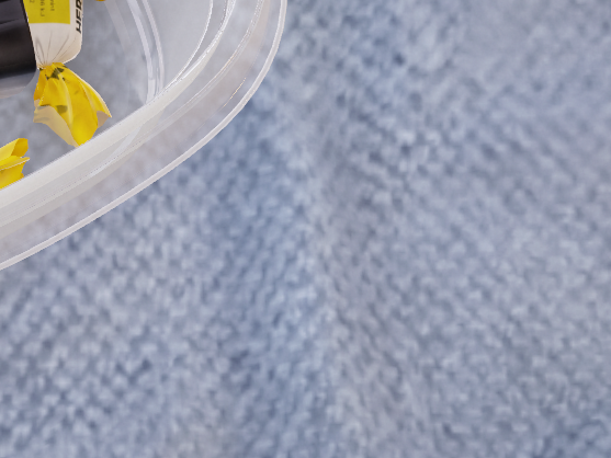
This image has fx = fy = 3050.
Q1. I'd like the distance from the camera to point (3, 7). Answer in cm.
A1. 42.2cm

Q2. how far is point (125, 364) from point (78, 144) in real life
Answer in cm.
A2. 4.9cm

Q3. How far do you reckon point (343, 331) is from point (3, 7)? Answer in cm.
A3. 20.3cm

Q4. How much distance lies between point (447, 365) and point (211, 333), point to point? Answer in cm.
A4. 4.8cm

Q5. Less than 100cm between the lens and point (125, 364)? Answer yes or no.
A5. yes

